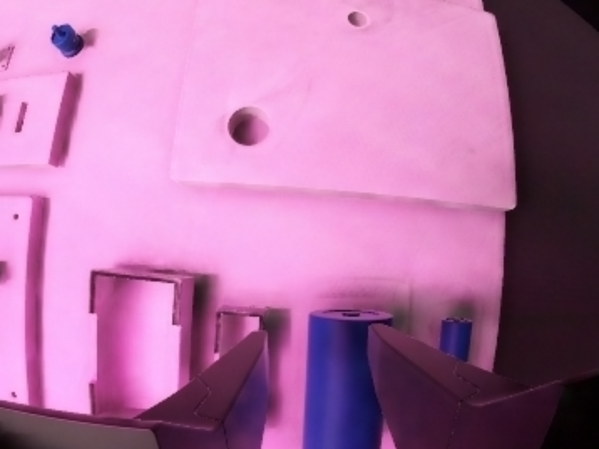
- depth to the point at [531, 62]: 18.0 centimetres.
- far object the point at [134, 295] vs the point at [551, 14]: The point at [551, 14].
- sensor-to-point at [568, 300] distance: 16.7 centimetres.
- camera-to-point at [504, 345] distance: 16.3 centimetres.
